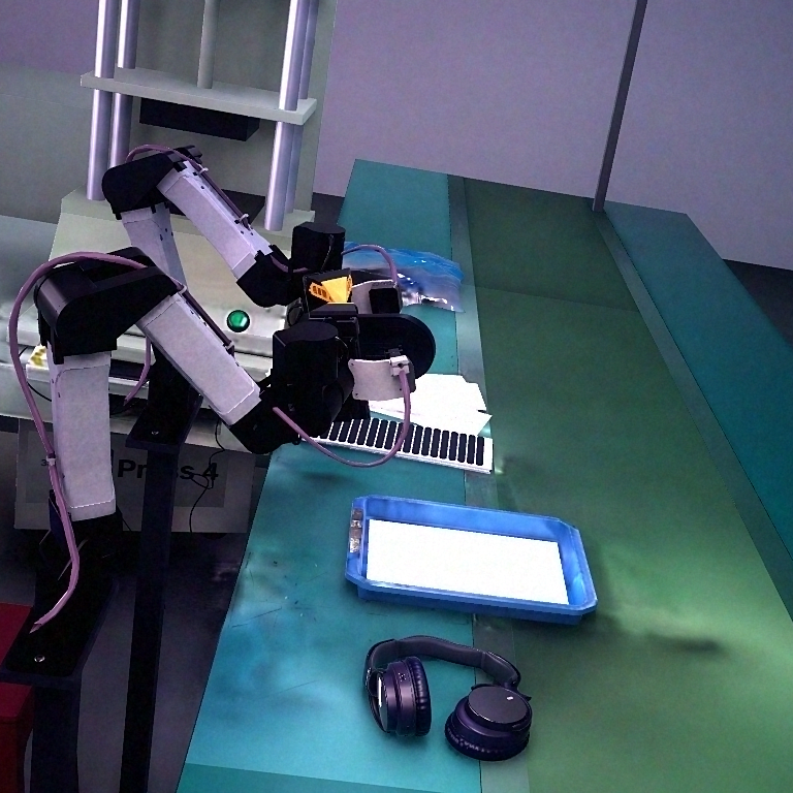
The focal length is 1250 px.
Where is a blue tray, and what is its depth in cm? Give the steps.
Position in the image: (471, 518)
Endpoints: (348, 544), (590, 574)
Apparent span = sqrt((590 - 348)^2 + (574 - 544)^2) = 244 px
Actual span ≈ 32.5 cm
Depth = focal length * actual span / apparent span = 1250 * 32.5 / 244 = 166.5 cm
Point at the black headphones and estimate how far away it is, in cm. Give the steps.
Position in the image: (504, 709)
Endpoints: (362, 674), (531, 717)
Apparent span = sqrt((531 - 362)^2 + (717 - 674)^2) = 174 px
Actual span ≈ 19.0 cm
Depth = focal length * actual span / apparent span = 1250 * 19.0 / 174 = 136.5 cm
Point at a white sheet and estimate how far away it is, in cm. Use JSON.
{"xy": [448, 398], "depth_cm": 224.1}
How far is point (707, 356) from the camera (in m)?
2.755
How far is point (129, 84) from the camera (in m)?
2.635
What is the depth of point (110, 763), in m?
2.321
